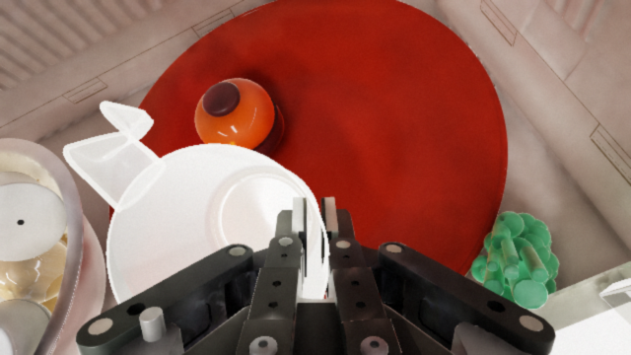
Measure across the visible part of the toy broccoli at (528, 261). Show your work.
True size ≈ 4.0 cm
Endpoints: (484, 238), (556, 276)
Apparent size = √((556 − 484)² + (276 − 238)²) = 81 px
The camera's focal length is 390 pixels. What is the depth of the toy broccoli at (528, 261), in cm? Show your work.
Depth = focal length × true size ÷ apparent size = 390 × 4.0 ÷ 81 = 19.3 cm
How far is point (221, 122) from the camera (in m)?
0.243
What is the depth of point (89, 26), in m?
0.287
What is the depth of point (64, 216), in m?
0.222
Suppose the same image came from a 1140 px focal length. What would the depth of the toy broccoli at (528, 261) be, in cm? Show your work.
Depth = focal length × true size ÷ apparent size = 1140 × 4.0 ÷ 81 = 56.3 cm
